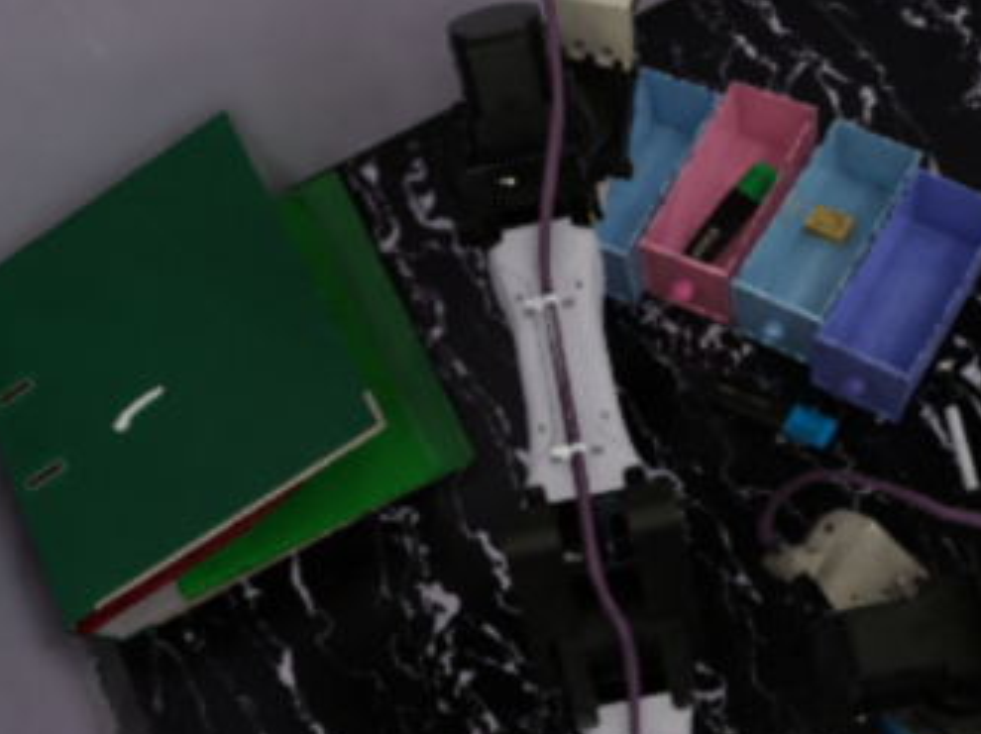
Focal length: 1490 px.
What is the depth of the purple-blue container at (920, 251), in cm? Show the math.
Real size: about 19.0 cm
Edges: (846, 398), (962, 187)
Size in the image = sqrt((962 - 846)^2 + (398 - 187)^2) = 241 px
Distance from the camera = focal length * real size / size in the image = 1490 * 19.0 / 241 = 117.5 cm
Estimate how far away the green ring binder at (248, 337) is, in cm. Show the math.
Real size: about 34.0 cm
Edges: (6, 463), (382, 268)
Size in the image = sqrt((382 - 6)^2 + (463 - 268)^2) = 424 px
Distance from the camera = focal length * real size / size in the image = 1490 * 34.0 / 424 = 119.5 cm
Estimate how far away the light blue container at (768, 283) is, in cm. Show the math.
Real size: about 19.0 cm
Edges: (761, 341), (874, 133)
Size in the image = sqrt((874 - 761)^2 + (341 - 133)^2) = 237 px
Distance from the camera = focal length * real size / size in the image = 1490 * 19.0 / 237 = 119.5 cm
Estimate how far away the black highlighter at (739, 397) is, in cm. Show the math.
Real size: about 7.0 cm
Edges: (705, 382), (787, 418)
Size in the image = sqrt((787 - 705)^2 + (418 - 382)^2) = 90 px
Distance from the camera = focal length * real size / size in the image = 1490 * 7.0 / 90 = 115.9 cm
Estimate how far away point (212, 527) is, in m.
1.08
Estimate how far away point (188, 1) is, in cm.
109.6
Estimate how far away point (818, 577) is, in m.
0.87
